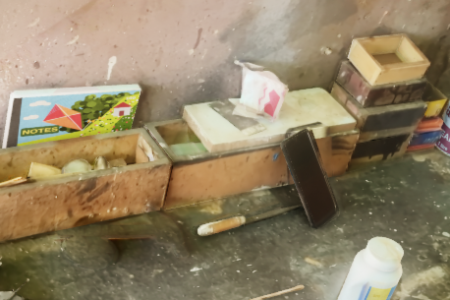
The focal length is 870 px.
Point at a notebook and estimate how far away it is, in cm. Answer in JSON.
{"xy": [53, 113], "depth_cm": 140.9}
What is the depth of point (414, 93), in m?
1.657
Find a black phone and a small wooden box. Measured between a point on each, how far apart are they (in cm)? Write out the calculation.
Black phone: at (317, 214), depth: about 154.8 cm
Small wooden box: at (406, 63), depth: about 159.3 cm
Gap in the image plane: about 32.5 cm
Depth gap = 159.3 - 154.8 = 4.5 cm
Distance = sqrt(gap in the image plane^2 + depth gap^2) = sqrt(32.5^2 + 4.5^2) = 32.8 cm
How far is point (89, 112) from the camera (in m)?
1.443
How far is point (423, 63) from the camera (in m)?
1.609
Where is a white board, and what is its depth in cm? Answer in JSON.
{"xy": [309, 100], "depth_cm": 163.0}
